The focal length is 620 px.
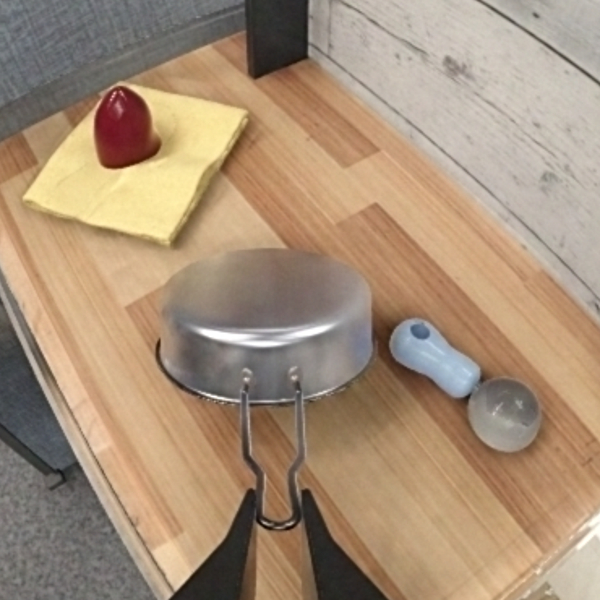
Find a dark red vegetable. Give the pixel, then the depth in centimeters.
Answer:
(125, 128), 32.9 centimeters

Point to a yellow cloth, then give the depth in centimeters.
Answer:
(182, 175), 34.3 centimeters

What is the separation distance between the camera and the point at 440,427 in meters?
0.28

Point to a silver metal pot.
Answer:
[239, 321]

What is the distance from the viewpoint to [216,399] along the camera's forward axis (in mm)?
233

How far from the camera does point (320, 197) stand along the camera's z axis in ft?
1.16

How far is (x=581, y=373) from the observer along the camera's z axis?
29.3cm

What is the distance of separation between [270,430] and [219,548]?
5.04 inches

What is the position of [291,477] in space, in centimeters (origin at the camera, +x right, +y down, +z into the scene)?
(-0.3, 5.5, 18.6)

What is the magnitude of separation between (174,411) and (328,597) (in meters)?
0.17

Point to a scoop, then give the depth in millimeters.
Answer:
(503, 409), 261 millimeters

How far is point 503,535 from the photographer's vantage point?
25.1 centimetres

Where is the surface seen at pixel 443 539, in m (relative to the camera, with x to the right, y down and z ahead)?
(0.063, 0.104, 0.251)

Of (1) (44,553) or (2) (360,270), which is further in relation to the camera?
(1) (44,553)

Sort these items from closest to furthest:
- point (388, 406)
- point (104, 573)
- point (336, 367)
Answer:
point (336, 367) → point (388, 406) → point (104, 573)

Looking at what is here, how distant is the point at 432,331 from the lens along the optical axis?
11.16 inches

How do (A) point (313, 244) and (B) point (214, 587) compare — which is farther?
(A) point (313, 244)

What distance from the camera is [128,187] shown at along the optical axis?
34.4 cm

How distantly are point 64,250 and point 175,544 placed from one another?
0.581 ft

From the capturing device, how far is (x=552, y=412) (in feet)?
0.92

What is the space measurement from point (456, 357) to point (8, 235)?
0.26 metres
